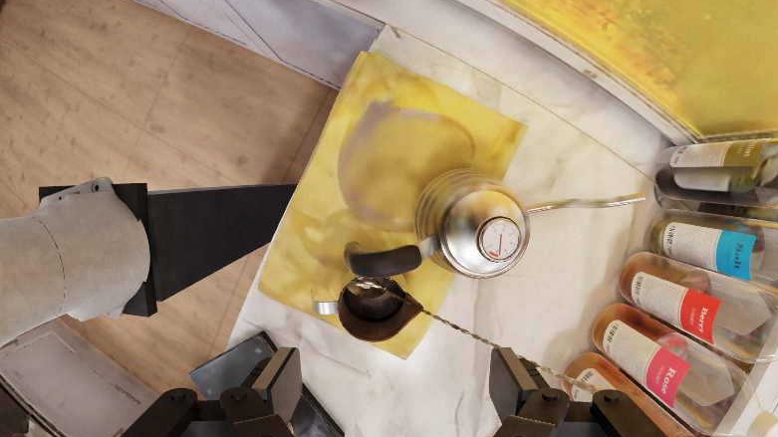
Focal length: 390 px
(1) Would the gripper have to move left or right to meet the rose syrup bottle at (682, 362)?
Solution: right
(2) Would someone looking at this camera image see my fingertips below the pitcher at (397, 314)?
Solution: yes
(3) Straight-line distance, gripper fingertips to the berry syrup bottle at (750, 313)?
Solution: about 30.7cm
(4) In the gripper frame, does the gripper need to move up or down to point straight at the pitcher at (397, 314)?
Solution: down
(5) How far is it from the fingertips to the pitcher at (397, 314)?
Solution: about 28.6cm
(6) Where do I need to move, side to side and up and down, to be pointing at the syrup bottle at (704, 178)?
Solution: right by 33.7cm; up by 8.1cm
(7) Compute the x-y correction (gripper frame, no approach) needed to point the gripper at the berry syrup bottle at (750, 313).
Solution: right by 29.6cm; down by 3.1cm
